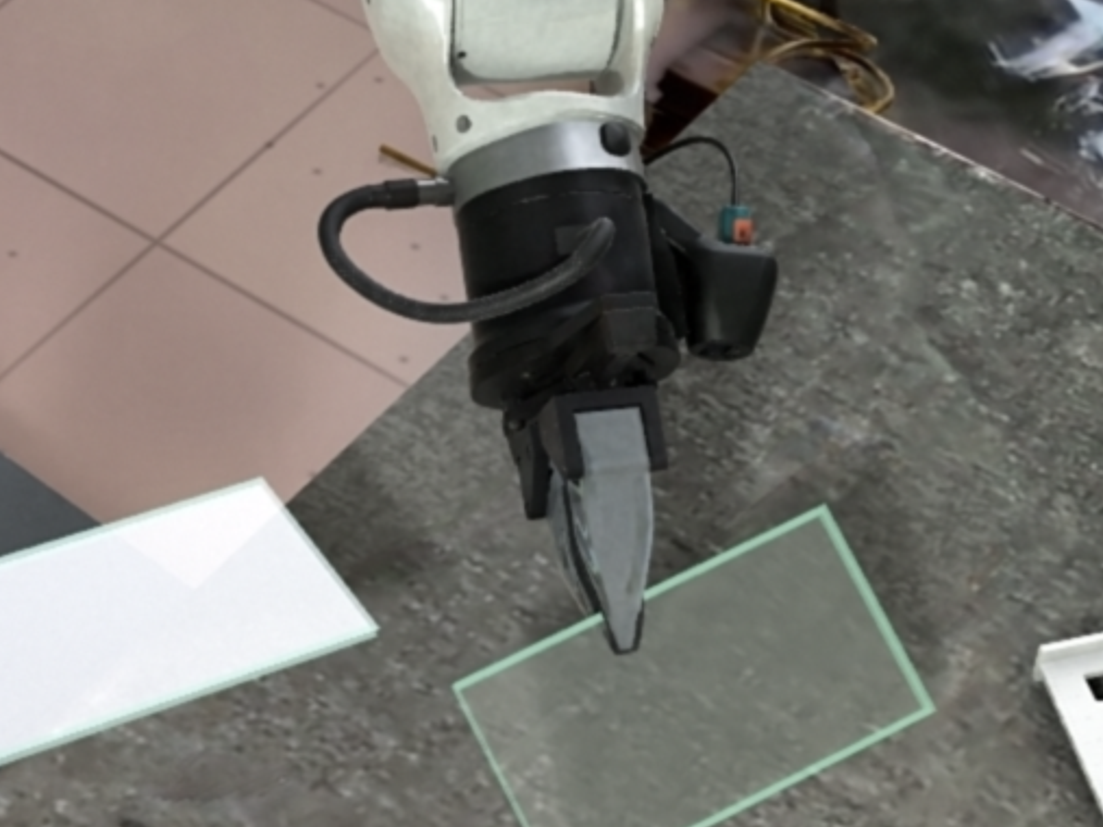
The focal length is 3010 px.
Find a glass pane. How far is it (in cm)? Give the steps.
Pixel: (631, 780)
Edge pixels: (504, 794), (878, 603)
Apparent size = √((878 − 504)² + (794 − 603)²) = 420 px
Real size ≈ 16.0 cm
Depth = focal length × real size ÷ apparent size = 3010 × 16.0 ÷ 420 = 114.7 cm
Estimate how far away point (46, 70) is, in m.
2.541
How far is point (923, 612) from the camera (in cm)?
115.5
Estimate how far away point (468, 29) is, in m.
1.116
